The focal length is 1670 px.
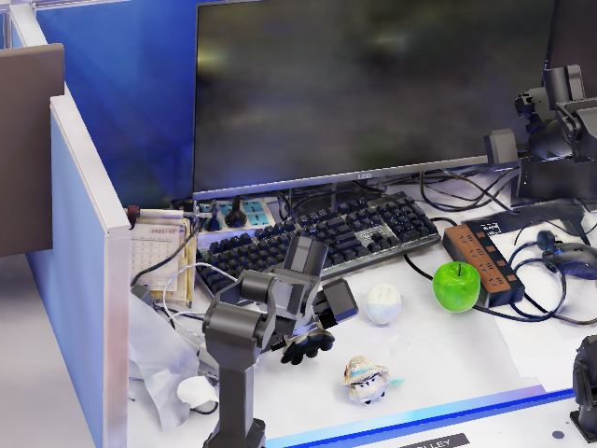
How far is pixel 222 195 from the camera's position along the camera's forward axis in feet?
9.193

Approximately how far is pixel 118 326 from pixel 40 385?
1.184 feet

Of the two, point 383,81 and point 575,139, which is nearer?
point 575,139

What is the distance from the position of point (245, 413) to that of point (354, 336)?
51.4 cm

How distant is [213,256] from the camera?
9.243 ft

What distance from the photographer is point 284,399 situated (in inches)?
102.82

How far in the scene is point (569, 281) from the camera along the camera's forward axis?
9.510 ft

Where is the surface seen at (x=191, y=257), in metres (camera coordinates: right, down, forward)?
(-0.175, 0.054, 2.743)

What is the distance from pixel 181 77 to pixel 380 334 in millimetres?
548

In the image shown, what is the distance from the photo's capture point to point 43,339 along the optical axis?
2683 millimetres

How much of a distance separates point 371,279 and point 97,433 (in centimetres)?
61.8

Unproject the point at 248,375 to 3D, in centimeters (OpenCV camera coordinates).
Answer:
(-6.6, 20.1, 222.1)

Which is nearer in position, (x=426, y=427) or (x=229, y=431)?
(x=229, y=431)

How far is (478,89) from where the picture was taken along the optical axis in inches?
111.99

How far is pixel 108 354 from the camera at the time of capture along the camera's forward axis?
2314 millimetres

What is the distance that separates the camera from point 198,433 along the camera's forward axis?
8.323 feet
